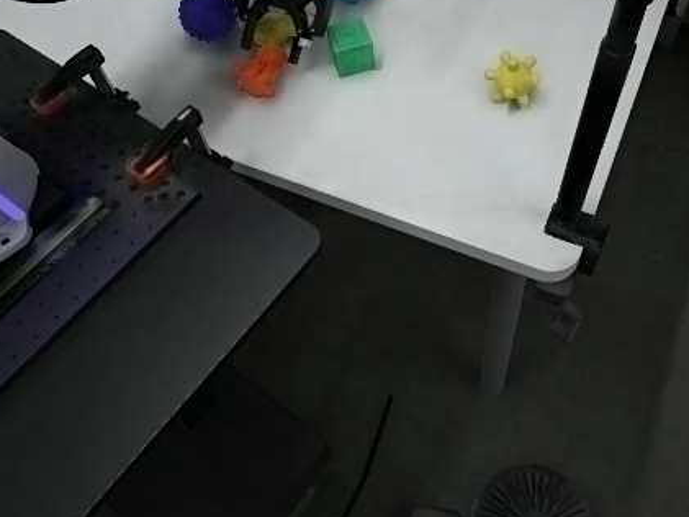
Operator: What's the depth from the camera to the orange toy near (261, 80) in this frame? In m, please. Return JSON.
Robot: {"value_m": 0.957}
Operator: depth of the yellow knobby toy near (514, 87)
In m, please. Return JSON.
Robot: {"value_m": 0.897}
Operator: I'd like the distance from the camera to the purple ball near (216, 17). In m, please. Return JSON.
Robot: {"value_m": 0.992}
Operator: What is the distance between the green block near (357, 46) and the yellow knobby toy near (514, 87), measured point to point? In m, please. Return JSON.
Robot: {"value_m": 0.220}
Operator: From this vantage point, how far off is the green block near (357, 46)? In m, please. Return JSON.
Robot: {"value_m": 0.944}
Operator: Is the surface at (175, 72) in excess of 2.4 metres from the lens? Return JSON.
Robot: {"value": false}
